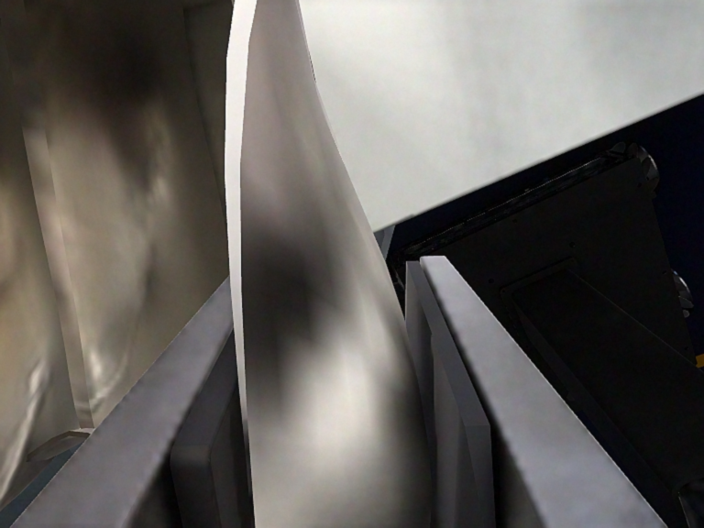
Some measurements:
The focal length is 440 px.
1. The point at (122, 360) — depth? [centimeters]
24.3cm.
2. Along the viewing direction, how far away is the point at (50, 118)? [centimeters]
16.2cm.
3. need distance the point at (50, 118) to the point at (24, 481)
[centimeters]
18.3cm.
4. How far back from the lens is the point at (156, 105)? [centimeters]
26.5cm.
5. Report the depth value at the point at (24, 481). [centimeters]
22.2cm.
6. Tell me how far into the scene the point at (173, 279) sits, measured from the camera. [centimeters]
29.9cm.
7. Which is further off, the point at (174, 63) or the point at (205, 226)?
The point at (205, 226).
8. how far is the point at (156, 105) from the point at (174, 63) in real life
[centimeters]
5.0cm.
